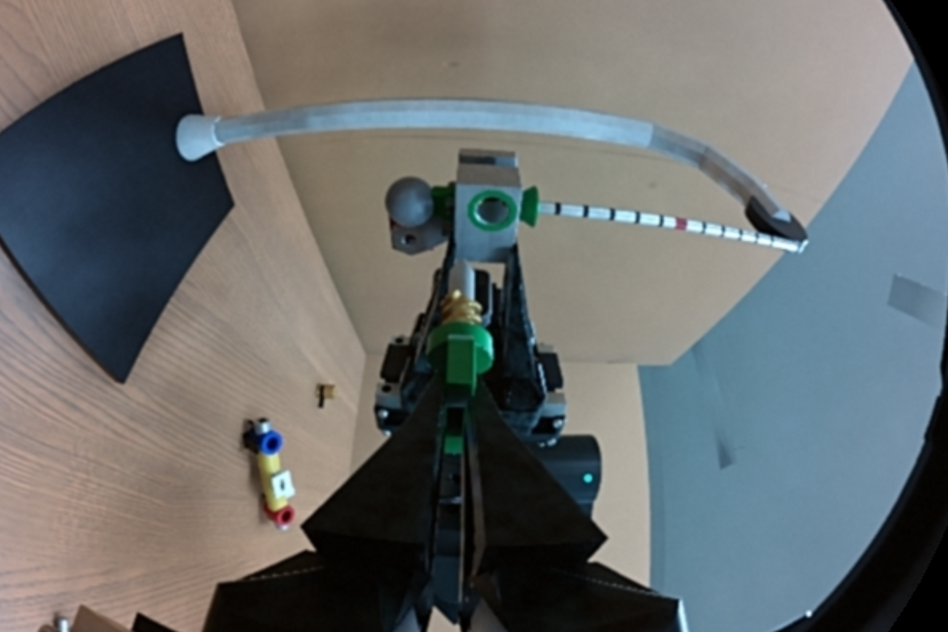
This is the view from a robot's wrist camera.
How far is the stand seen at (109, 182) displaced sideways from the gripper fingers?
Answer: 247 mm left
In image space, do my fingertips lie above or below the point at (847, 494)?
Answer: above
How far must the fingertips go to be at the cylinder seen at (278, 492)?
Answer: 439 mm
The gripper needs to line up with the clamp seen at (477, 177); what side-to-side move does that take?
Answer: 7 mm right
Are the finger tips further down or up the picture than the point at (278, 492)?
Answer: up
